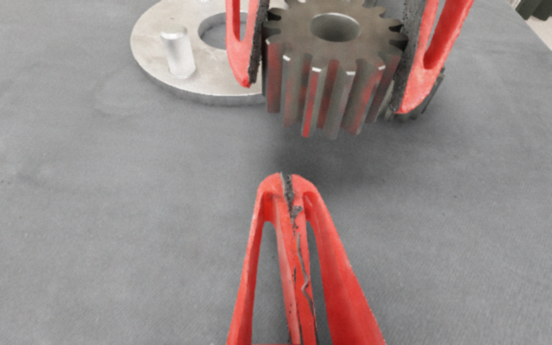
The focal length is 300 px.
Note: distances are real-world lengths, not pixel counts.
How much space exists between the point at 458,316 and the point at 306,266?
0.284ft

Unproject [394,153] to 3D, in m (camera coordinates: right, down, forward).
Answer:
(0.063, -0.010, 0.158)

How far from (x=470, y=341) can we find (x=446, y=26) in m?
0.11

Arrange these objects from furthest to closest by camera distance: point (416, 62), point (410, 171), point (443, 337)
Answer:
point (410, 171)
point (443, 337)
point (416, 62)

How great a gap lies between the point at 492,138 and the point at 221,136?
151 mm

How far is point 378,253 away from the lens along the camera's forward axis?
126 millimetres

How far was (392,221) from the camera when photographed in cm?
13.5

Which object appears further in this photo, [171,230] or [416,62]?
[171,230]

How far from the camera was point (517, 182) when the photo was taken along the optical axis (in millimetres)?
150

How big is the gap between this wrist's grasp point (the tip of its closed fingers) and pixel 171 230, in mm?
58

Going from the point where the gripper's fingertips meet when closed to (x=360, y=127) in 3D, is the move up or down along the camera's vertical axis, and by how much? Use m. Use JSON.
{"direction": "up", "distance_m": 0.021}

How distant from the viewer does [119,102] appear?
0.17 metres

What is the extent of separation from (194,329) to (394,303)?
0.07 m

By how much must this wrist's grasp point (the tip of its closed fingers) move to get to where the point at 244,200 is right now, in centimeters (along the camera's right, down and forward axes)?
(-1.8, 0.6, 3.5)

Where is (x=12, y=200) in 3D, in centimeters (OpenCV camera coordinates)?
(-11.8, 1.3, 13.4)

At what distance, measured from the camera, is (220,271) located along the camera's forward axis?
4.69 inches

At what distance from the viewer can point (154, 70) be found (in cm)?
17.8

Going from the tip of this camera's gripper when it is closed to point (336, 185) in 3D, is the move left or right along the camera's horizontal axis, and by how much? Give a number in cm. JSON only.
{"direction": "right", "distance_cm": 2.6}

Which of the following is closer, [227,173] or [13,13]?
[227,173]

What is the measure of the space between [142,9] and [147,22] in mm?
38

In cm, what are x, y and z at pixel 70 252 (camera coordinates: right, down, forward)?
(-8.4, 3.2, 12.1)

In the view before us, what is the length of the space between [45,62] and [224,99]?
12.4cm

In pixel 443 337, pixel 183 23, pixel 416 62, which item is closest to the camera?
pixel 416 62

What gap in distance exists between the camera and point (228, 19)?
0.273 ft

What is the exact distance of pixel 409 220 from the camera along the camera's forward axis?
0.14m

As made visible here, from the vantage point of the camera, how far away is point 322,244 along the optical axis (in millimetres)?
83

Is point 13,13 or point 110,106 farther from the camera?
point 13,13
